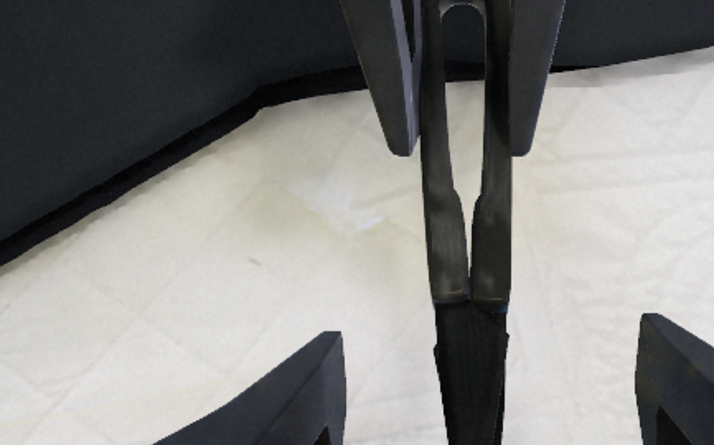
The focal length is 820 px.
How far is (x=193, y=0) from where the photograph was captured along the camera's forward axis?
0.857 feet

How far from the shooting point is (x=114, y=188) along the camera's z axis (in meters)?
0.255

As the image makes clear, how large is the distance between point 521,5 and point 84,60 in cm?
17.8

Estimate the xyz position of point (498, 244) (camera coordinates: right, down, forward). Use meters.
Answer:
(0.023, 0.003, 0.129)

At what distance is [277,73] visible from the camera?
25.2cm

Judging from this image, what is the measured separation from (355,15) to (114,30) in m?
0.163

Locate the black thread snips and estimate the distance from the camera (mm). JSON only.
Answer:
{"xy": [470, 435], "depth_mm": 120}

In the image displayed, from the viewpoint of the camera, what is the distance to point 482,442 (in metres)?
0.119

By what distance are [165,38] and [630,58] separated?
0.468 feet

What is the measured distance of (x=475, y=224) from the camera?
0.131 m

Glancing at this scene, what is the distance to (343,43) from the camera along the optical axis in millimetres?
251

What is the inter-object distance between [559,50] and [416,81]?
11.7 centimetres

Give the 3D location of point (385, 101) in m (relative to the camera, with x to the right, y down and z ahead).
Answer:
(0.005, -0.019, 0.127)

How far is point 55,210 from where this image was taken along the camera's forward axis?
0.253m

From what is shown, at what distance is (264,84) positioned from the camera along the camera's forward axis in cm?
25.3
